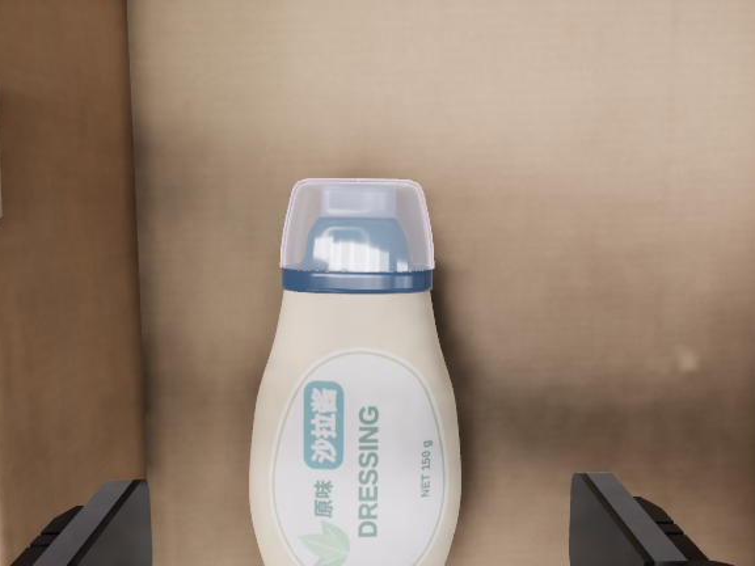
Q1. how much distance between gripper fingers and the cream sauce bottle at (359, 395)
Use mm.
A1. 84 mm

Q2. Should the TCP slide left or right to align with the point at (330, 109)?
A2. left

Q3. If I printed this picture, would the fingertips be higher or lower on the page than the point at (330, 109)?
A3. lower

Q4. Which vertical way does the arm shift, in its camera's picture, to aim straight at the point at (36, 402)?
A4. up

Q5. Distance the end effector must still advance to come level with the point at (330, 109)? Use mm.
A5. 123 mm

